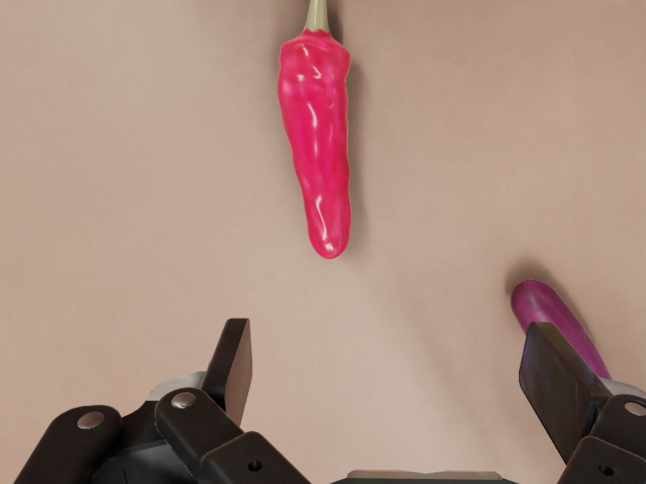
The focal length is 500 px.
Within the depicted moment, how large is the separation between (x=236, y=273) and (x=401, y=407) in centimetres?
17.3

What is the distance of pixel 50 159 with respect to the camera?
0.34 metres

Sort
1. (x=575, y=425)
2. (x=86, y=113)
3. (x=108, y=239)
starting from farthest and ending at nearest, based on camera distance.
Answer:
(x=108, y=239) → (x=86, y=113) → (x=575, y=425)

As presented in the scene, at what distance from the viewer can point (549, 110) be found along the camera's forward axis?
0.33m

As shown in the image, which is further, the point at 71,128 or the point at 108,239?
the point at 108,239

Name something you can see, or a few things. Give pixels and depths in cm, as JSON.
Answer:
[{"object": "red chili pepper", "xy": [311, 87], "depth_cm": 28.3}]

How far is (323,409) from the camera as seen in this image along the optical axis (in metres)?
0.40

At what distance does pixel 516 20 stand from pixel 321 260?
203mm

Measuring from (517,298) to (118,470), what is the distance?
0.30 metres

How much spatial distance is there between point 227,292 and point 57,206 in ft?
0.43

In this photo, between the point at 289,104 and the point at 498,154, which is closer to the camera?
the point at 289,104

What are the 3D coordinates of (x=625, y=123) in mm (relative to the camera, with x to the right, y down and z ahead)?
(204, -80, 329)

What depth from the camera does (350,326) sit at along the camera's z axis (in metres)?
0.38

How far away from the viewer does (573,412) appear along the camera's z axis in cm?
12.3

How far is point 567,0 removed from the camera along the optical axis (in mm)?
306

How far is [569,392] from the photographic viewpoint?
12.5 cm

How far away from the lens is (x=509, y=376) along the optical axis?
391mm

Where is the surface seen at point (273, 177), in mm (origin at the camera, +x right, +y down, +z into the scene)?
(-34, -44, 341)
